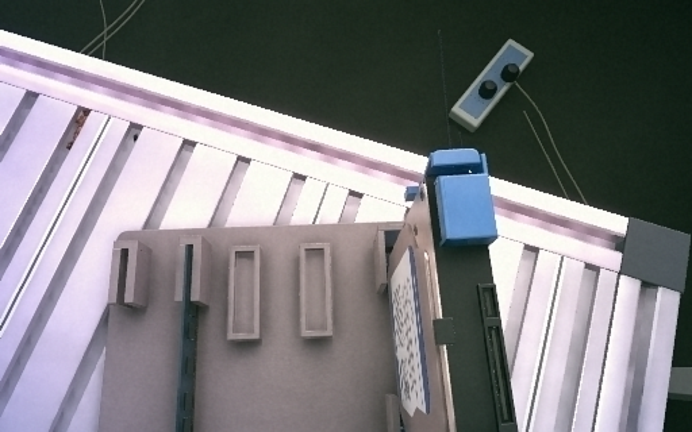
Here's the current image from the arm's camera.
Of the white blue box at (480, 97) and the memory module at (189, 366), the one in front from the camera's view is the memory module.
Point (477, 26) has a depth from the camera of 132.5 centimetres.
Between point (531, 328) and the white blue box at (480, 97), the distance is 99.5 centimetres.
